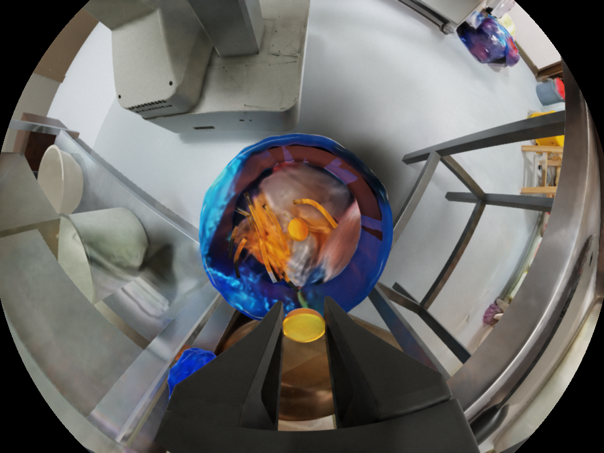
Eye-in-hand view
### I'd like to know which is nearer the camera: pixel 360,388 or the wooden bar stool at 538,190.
pixel 360,388

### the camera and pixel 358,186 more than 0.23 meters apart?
yep

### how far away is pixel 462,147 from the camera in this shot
approx. 40.4 centimeters

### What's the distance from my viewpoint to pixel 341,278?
approx. 48.9 centimeters

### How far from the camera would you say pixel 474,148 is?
approx. 37.3 centimeters

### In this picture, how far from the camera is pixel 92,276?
approx. 34.4 centimeters

